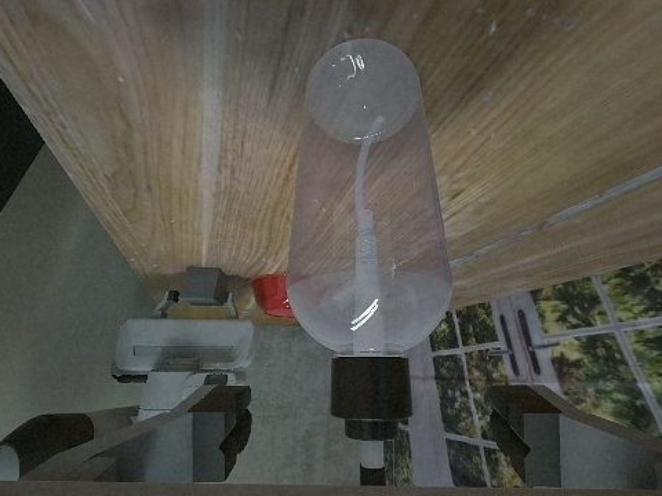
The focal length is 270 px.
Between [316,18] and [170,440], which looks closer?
[170,440]

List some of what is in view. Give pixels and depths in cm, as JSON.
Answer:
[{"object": "dark grey block", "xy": [203, 285], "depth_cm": 45.3}, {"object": "clear dispenser bottle", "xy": [375, 263], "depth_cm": 8.5}]

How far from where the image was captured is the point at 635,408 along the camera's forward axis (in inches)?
14.87

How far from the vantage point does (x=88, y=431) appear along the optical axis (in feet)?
1.135

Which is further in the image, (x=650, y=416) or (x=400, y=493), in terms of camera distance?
(x=650, y=416)

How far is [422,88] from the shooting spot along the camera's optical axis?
0.163 meters

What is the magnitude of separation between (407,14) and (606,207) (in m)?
0.296

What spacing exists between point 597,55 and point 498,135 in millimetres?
62

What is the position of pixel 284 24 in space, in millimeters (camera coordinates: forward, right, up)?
(138, -22, 113)

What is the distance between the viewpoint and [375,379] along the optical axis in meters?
0.089

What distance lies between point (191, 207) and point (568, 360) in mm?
656

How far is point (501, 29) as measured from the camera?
13.2cm

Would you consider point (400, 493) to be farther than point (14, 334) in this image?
No

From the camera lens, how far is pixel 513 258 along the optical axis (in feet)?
1.292

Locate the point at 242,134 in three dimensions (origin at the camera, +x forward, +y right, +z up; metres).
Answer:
(0.204, -0.064, 0.084)

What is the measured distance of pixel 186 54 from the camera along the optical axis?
15.5 cm

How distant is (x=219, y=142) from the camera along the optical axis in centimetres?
21.3

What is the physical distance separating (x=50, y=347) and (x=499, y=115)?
1.131 metres
